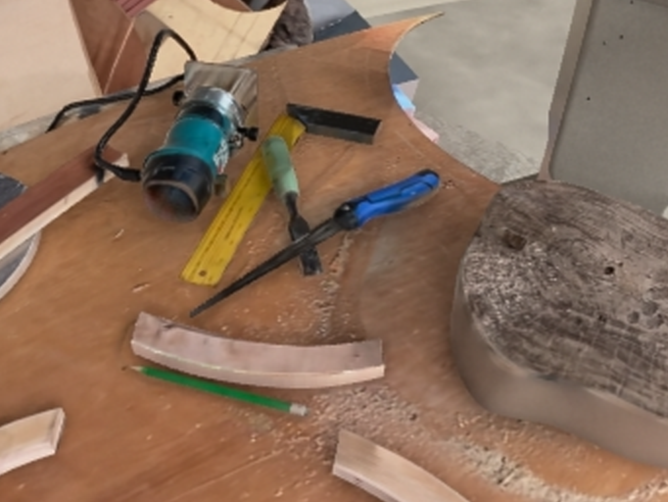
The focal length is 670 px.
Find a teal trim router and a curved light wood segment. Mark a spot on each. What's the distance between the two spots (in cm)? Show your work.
Teal trim router: pixel (204, 150), depth ≈ 64.8 cm
Curved light wood segment: pixel (294, 373), depth ≈ 52.9 cm
Offset across the image ≈ 23.3 cm
Depth offset = 64.8 - 52.9 = 11.9 cm
Total distance = sqrt(offset across the image^2 + depth offset^2) = sqrt(23.3^2 + 11.9^2) = 26.2 cm
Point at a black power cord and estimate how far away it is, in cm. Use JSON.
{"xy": [120, 173], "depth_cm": 64.5}
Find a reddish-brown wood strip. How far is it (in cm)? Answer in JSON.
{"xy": [75, 185], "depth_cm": 64.5}
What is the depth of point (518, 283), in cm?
55.3
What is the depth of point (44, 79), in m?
1.244
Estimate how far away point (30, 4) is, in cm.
117.5
